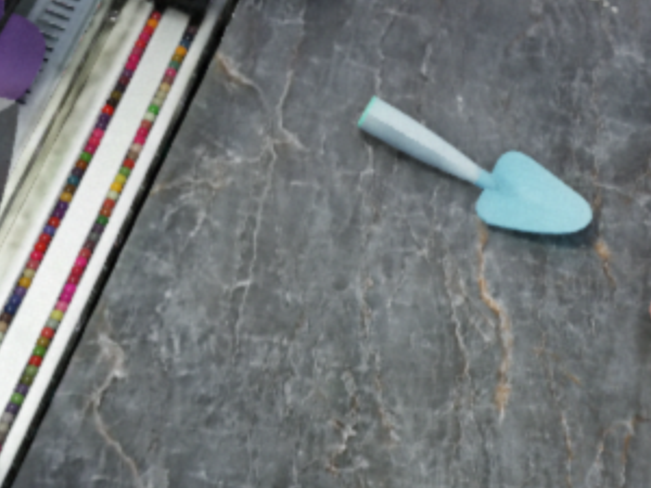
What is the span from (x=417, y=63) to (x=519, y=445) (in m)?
0.348

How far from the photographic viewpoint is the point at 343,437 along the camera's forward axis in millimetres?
1134

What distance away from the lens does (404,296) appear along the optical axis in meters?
1.206

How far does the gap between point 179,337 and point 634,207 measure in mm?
397

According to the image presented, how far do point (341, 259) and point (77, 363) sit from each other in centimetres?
21.5

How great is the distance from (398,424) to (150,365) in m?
0.179

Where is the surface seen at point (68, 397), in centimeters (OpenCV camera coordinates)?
(-17.4, 10.5, 110.9)

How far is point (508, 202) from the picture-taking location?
1.262 metres

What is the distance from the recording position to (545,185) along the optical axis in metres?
1.272

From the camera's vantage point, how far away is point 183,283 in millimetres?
1174

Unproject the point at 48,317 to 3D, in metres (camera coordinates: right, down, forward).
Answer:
(-0.192, 0.052, 1.144)

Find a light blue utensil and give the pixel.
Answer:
(528, 187)

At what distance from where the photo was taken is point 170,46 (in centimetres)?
128.7

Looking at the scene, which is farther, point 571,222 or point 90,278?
point 571,222

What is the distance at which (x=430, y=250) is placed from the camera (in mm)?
1232

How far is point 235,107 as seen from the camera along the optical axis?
1.265 m
